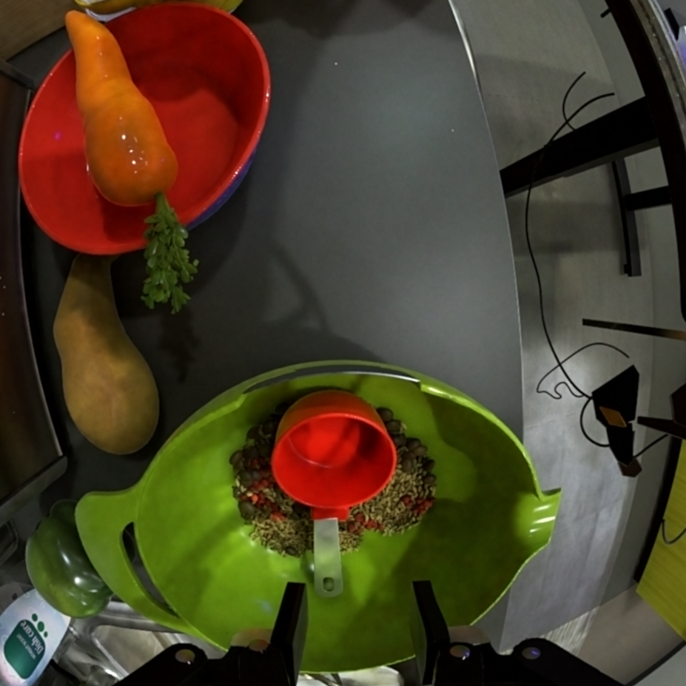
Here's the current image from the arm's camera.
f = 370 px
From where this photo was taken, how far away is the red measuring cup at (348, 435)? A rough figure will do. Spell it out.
twenty centimetres
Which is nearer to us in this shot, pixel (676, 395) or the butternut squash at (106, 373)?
the butternut squash at (106, 373)
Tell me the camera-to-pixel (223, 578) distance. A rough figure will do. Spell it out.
eighteen centimetres
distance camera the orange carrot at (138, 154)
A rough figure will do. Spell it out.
twelve centimetres
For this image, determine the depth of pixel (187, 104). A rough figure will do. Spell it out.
seventeen centimetres
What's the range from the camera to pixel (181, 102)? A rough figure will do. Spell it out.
seventeen centimetres
